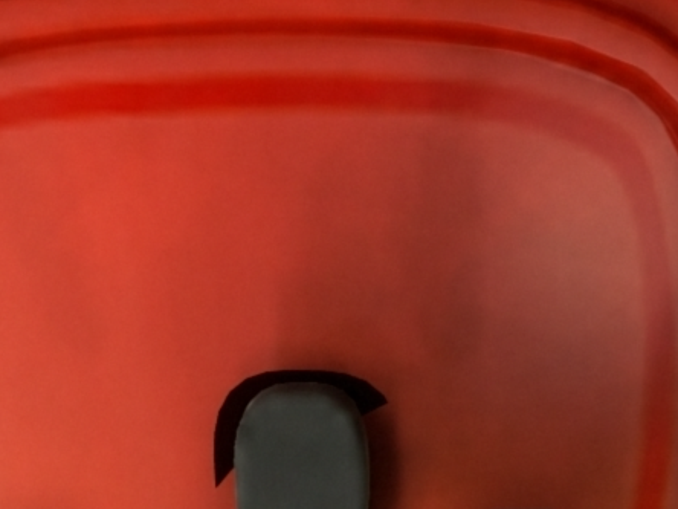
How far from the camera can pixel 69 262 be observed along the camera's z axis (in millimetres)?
102

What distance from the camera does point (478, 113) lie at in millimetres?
92

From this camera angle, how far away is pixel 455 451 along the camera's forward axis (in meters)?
0.102

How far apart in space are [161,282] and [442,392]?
4.2 centimetres

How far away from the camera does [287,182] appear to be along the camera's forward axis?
0.097 meters

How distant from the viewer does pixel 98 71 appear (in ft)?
0.317

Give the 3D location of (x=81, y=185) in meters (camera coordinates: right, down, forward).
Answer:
(-0.034, -0.009, 0.100)

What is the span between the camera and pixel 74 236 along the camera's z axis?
0.101 metres

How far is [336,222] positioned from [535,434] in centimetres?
4.1

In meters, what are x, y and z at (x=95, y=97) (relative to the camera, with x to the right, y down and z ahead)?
(-0.031, -0.020, 0.097)

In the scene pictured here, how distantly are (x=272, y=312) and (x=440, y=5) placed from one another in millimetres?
45

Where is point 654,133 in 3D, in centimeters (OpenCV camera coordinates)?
(4.1, -1.5, 9.0)

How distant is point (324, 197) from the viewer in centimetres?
9.7

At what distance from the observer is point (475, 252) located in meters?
0.096

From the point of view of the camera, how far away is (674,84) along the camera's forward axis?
0.284 feet

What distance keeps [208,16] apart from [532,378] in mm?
63
